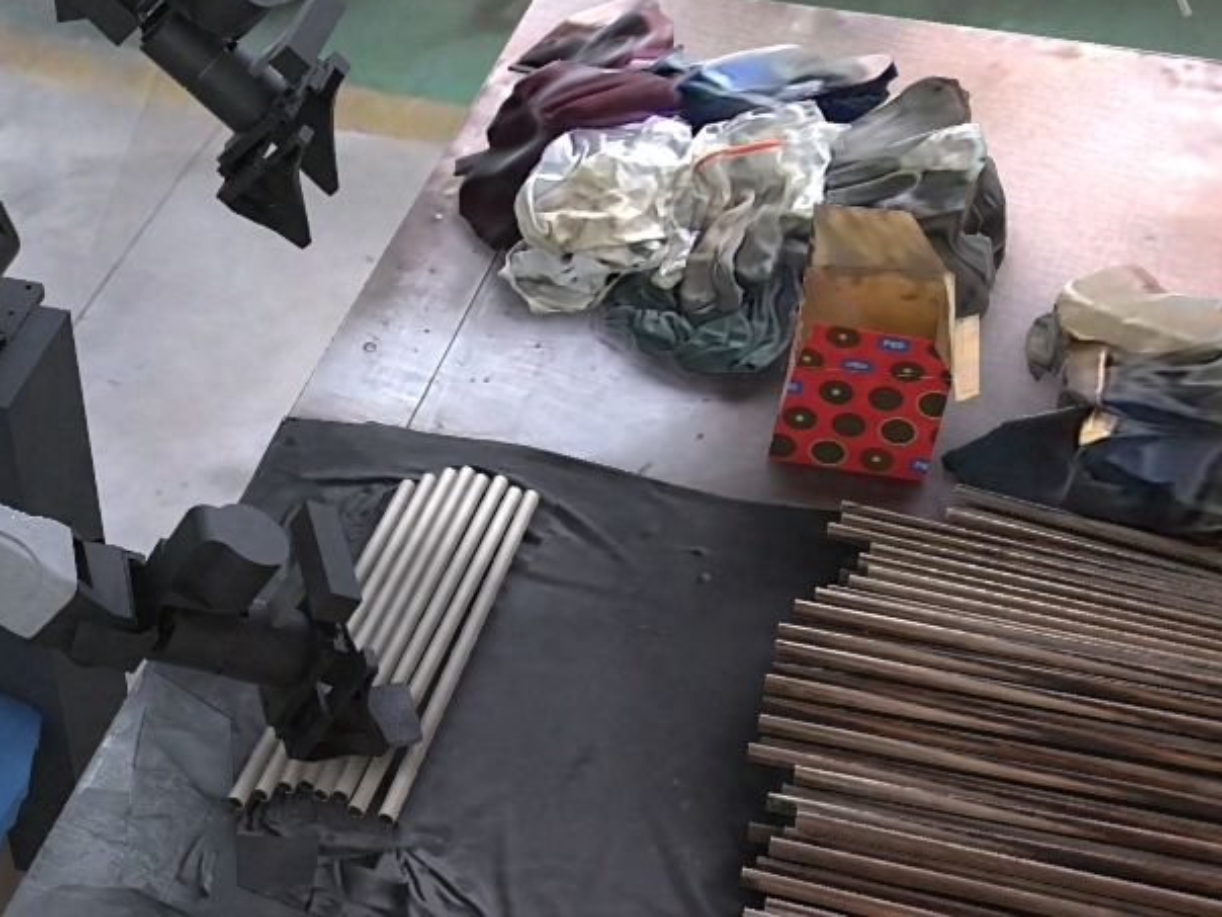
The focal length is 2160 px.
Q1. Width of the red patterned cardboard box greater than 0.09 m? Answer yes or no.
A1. yes

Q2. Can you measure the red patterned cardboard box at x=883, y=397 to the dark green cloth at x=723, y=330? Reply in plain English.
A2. Straight-line distance, the red patterned cardboard box at x=883, y=397 to the dark green cloth at x=723, y=330: 0.19 m.

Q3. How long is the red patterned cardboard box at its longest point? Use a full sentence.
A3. Measured end to end, the red patterned cardboard box is approximately 0.22 m.

